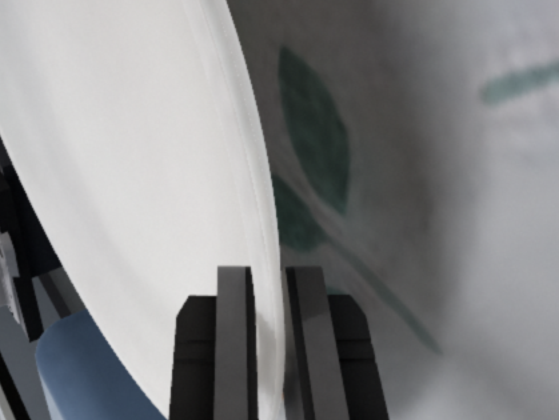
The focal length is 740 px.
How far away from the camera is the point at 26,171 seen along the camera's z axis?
27.4cm

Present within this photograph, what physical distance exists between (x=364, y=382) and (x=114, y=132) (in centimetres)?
11.4

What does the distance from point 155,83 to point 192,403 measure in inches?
3.07

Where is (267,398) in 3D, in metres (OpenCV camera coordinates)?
(-0.002, 0.035, 0.137)

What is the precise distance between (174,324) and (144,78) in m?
0.09

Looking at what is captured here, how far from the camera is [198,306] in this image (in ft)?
0.42

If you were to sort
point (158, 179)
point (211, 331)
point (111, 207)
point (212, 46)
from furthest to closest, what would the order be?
point (111, 207) > point (158, 179) > point (211, 331) > point (212, 46)

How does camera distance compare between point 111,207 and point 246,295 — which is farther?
point 111,207

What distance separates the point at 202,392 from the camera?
0.12 metres

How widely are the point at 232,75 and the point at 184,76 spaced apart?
0.05 metres

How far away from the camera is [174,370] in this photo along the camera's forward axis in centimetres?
11.9

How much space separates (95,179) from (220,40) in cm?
15.1

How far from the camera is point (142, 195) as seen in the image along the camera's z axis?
0.20m

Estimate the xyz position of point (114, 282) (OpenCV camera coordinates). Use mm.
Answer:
(-58, 25, 254)

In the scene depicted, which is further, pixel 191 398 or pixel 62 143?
pixel 62 143

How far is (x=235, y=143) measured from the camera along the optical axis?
10.6cm

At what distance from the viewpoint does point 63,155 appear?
262 mm

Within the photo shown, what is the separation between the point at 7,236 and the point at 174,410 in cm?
53.5

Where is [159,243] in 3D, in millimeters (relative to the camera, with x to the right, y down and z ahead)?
(-34, 10, 209)

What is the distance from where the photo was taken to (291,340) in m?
0.12

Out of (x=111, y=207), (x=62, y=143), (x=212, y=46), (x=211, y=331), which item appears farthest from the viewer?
(x=62, y=143)

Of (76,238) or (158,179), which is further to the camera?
(76,238)

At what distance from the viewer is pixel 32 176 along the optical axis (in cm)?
27.3
